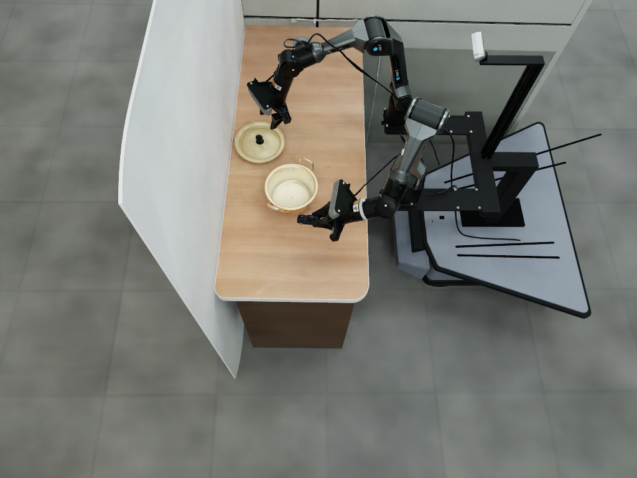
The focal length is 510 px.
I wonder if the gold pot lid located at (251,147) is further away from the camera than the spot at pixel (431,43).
No
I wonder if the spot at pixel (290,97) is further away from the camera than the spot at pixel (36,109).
No
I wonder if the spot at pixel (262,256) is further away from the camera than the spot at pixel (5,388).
No
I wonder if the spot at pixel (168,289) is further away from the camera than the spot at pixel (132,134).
Yes
